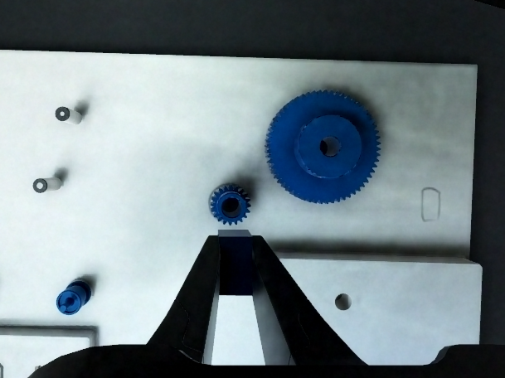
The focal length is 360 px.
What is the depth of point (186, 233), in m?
0.211
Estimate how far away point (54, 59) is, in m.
0.209
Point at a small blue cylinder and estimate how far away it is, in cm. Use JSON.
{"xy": [78, 290], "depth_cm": 20.0}
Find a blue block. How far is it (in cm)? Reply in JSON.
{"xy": [240, 257], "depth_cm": 12.9}
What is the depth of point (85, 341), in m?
0.203
